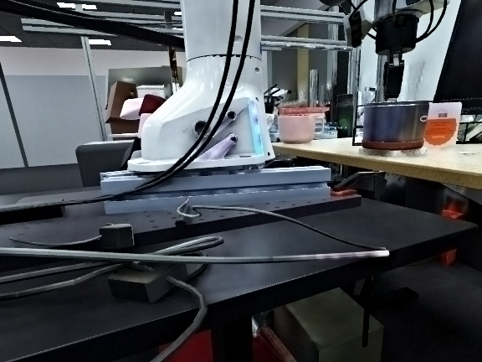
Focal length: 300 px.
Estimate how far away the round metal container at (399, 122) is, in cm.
53.1
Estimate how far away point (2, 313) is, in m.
0.199
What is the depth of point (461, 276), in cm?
162.4
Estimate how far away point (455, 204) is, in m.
1.745
